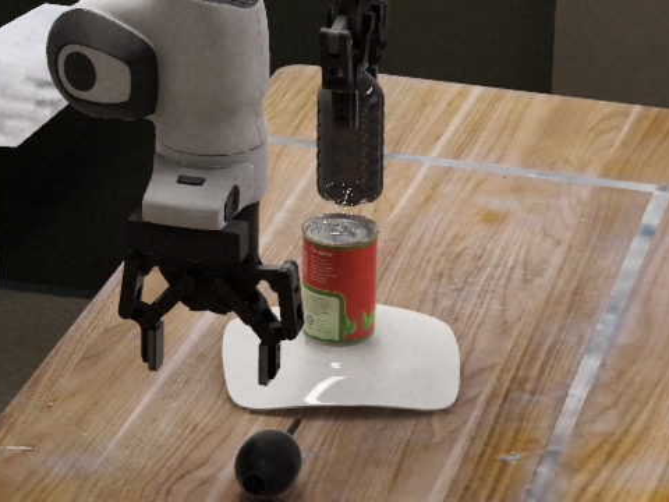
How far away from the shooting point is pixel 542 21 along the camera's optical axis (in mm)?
4996

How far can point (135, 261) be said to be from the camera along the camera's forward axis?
9.274 ft

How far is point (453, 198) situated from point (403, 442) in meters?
0.535

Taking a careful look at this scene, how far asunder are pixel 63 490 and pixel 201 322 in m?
0.346

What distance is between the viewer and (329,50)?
299.3 cm

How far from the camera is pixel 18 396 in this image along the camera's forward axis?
10.200ft

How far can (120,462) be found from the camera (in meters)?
3.000

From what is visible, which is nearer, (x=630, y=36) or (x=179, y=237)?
(x=179, y=237)

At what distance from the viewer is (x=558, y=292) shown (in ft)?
10.935

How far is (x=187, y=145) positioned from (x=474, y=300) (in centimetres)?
63.4

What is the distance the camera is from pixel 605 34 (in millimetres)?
4929

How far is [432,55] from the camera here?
5058 millimetres

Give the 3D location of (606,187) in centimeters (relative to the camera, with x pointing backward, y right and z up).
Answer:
(-356.5, 27.3, 6.4)

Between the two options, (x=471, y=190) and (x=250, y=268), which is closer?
(x=250, y=268)

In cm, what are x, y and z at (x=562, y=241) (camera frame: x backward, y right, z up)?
(-343.9, 22.0, 0.9)

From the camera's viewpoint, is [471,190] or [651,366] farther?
[471,190]

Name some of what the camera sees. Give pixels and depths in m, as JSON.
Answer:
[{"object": "plastic bottle", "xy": [351, 152], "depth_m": 3.066}, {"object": "soup can", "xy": [343, 257], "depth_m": 3.108}]

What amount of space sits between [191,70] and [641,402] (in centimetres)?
62.1
